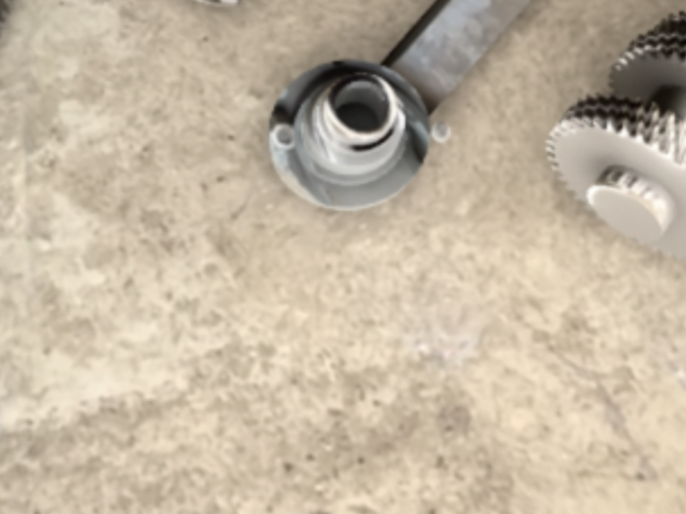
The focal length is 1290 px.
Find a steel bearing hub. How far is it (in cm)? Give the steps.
Location: (367, 121)
Endpoints: (293, 189), (403, 79)
Apparent size = sqrt((403 - 293)**2 + (189 - 79)**2) = 156 px
True size ~ 13.1 cm
Distance from the camera = focal length * true size / apparent size = 1290 * 13.1 / 156 = 108.3 cm
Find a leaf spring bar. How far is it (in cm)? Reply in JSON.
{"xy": [462, 7], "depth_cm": 112.0}
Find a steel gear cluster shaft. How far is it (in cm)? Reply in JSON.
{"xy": [666, 132], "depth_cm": 96.5}
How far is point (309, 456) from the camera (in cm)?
105.8
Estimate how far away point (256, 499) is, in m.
1.05
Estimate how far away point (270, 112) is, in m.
1.10
